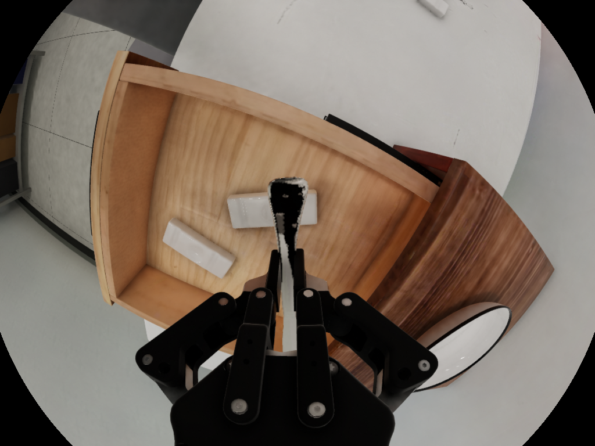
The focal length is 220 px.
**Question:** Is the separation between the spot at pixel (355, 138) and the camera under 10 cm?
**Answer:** no

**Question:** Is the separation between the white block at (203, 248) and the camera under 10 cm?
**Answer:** no

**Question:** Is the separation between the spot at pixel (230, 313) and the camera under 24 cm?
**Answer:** yes

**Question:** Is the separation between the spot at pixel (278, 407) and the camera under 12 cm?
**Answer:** yes

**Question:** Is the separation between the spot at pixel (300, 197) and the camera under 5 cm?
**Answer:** no

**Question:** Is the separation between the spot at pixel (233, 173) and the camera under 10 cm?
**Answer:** no

